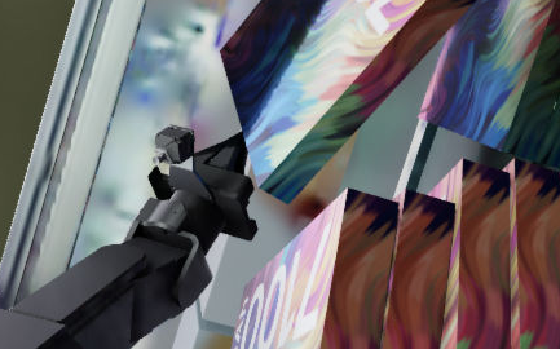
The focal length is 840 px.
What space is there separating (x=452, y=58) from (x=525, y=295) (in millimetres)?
564

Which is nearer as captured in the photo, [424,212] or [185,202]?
[424,212]

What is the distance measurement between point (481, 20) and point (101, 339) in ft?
1.93

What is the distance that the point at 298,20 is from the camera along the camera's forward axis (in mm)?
859

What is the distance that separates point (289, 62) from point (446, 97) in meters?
0.27

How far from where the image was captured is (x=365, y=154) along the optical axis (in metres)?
1.52

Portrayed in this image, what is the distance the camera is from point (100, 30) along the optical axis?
740 millimetres

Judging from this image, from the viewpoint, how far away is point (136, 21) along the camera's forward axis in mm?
743

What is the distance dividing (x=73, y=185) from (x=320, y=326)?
1.110ft

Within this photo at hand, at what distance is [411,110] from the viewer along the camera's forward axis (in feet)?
4.36

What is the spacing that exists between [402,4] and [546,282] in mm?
284

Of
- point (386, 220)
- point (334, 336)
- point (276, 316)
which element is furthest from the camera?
point (276, 316)

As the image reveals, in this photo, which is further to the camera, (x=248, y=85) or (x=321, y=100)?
(x=248, y=85)

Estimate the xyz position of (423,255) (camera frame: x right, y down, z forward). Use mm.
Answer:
(90, 51, 532)

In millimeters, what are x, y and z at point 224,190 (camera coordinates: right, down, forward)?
(-51, 15, 771)

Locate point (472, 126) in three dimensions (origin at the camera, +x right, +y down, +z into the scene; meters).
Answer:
(0.209, -0.053, 0.913)

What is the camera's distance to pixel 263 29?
91.9 centimetres

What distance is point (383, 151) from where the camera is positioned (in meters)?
1.42

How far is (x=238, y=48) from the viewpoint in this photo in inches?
37.32

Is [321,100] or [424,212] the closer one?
[424,212]

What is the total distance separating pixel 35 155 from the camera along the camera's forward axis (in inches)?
29.40

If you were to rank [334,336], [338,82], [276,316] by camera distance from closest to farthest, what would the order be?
[334,336] → [276,316] → [338,82]

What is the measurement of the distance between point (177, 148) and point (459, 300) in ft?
1.00
